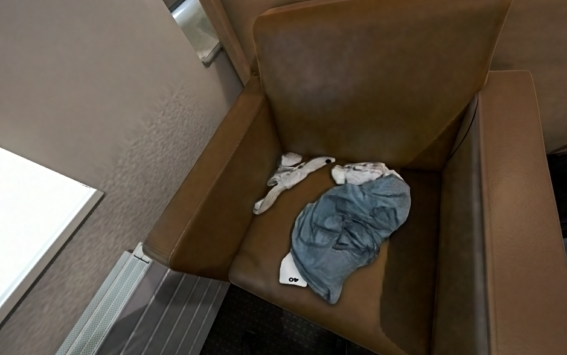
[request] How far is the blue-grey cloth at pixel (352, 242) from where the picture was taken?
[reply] Approx. 600 millimetres.
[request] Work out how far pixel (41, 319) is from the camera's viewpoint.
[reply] Approx. 538 millimetres.
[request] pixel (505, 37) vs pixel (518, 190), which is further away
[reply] Pixel (505, 37).
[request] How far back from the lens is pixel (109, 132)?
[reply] Approx. 590 millimetres.
